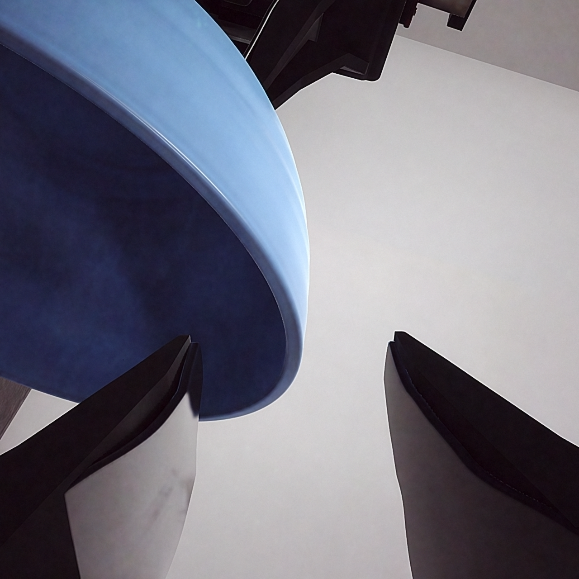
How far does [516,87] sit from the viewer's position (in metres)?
1.354

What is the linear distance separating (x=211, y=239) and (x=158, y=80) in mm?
91

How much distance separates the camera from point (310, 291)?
2.854 ft

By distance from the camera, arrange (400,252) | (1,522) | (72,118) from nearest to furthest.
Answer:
(1,522) → (72,118) → (400,252)

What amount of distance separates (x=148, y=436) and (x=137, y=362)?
113 millimetres

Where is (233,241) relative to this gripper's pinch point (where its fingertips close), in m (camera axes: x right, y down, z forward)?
(-0.014, -0.023, 0.063)

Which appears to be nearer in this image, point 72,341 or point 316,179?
point 72,341

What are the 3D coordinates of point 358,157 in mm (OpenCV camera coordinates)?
(114, -219, 1086)

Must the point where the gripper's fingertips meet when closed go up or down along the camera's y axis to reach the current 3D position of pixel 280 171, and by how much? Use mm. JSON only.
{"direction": "up", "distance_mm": 30}

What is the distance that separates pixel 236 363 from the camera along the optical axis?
0.532 feet

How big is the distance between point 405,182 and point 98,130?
940 mm

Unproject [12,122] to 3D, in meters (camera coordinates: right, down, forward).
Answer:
(-0.073, -0.044, 0.173)

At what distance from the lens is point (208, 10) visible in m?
0.277

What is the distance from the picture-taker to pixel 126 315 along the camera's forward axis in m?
0.190

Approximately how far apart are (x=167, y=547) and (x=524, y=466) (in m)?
0.047

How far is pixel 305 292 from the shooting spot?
0.384 ft

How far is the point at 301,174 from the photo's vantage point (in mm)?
1026

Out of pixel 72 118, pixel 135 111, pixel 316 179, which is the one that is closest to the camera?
pixel 135 111

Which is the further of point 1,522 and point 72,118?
point 72,118

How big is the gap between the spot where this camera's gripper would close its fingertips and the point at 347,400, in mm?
676

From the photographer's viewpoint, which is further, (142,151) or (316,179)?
(316,179)

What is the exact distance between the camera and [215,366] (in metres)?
0.169

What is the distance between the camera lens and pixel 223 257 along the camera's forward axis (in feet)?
0.572

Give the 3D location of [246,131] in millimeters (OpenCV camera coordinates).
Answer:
(-7, -24, 100)

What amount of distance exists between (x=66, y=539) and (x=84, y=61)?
0.178 ft

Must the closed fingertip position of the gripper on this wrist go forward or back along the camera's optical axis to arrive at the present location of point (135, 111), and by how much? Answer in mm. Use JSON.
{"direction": "back", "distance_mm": 26}

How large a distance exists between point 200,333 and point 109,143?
5.5 centimetres
